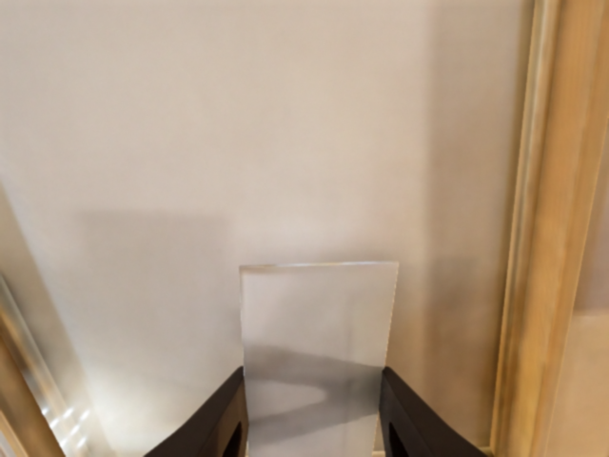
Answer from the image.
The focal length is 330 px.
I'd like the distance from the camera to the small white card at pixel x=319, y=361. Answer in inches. 3.7 in.
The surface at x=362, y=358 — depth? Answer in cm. The camera is 9.5 cm from the surface at x=362, y=358.
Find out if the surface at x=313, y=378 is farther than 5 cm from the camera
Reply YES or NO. YES
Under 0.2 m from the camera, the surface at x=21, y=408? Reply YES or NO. YES
